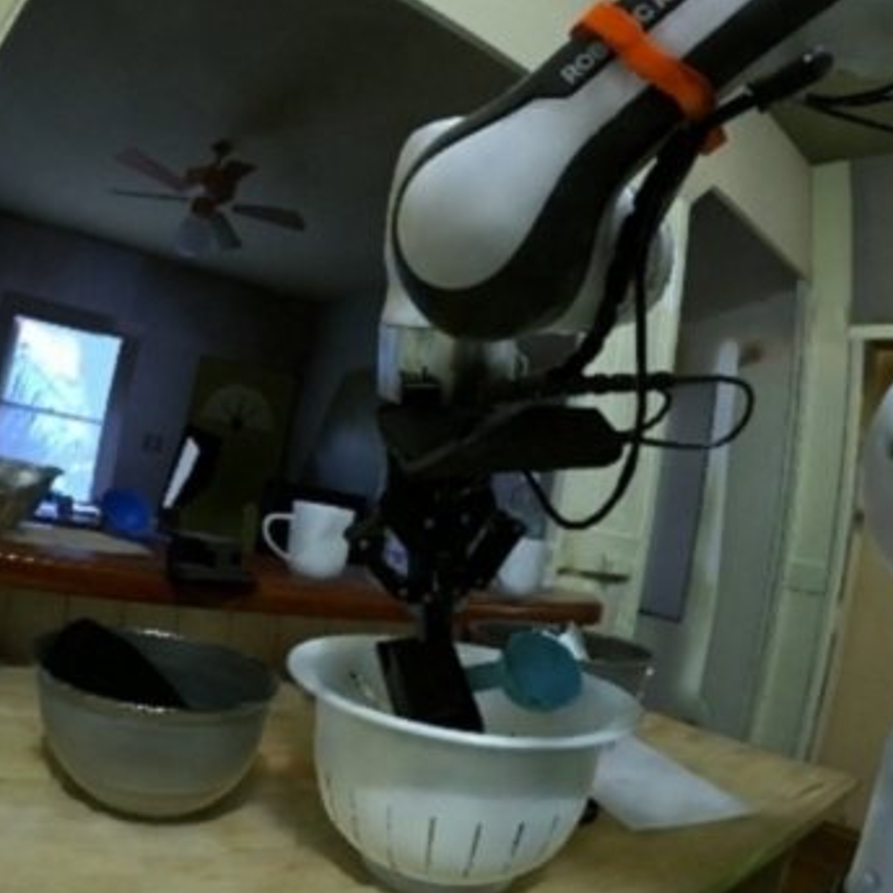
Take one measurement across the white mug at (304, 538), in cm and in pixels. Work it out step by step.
Real size ≈ 9.9 cm
Edges: (297, 578), (311, 503)
Apparent size = √((311 - 297)² + (578 - 503)²) = 76 px
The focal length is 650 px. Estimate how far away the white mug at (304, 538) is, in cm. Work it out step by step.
Depth = focal length · real size / apparent size = 650 · 9.9 / 76 = 84.7 cm
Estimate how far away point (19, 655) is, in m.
0.669
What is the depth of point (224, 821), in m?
0.439
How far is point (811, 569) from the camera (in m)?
2.011
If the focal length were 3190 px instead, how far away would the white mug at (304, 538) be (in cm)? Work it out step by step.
Depth = focal length · real size / apparent size = 3190 · 9.9 / 76 = 415.5 cm
